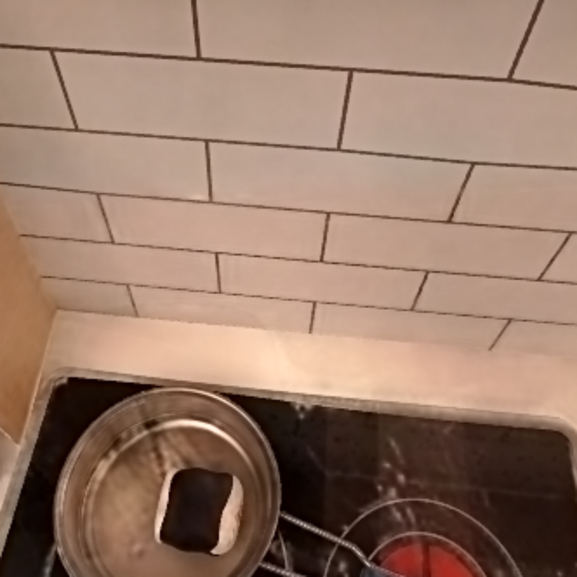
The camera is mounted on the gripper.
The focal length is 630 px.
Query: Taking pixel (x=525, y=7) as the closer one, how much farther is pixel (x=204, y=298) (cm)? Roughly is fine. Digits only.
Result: 16
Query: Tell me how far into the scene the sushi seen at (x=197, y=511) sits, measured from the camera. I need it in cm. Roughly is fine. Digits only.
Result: 27
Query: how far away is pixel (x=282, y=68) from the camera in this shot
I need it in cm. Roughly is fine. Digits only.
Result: 20
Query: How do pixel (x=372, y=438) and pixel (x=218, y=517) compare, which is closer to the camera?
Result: pixel (x=218, y=517)
